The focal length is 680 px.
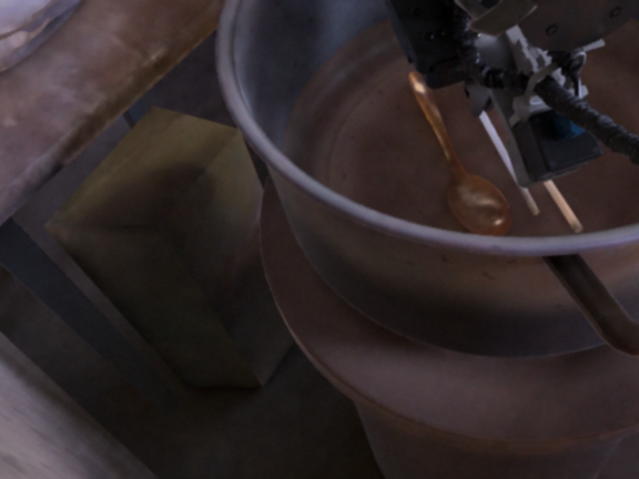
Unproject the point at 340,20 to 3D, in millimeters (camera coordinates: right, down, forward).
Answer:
(15, -160, 496)

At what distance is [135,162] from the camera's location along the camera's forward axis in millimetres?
647

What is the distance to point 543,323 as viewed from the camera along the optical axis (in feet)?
1.099

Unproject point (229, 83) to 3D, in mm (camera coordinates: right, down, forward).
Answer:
(-46, -79, 348)

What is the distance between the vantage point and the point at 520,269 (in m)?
0.292

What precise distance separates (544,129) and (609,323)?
4.27 inches

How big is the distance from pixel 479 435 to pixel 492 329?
77mm

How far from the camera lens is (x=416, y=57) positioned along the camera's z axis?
0.352m

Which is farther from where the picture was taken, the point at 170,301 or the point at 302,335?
the point at 170,301

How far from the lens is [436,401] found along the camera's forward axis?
401 millimetres

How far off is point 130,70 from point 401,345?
0.982ft

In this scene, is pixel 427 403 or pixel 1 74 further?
pixel 1 74

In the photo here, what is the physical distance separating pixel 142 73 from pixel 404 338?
292 mm

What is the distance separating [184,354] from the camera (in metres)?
0.844

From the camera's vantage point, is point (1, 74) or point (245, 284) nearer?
point (1, 74)

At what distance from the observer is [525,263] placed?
0.287m

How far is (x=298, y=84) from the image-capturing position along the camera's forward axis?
1.599 ft
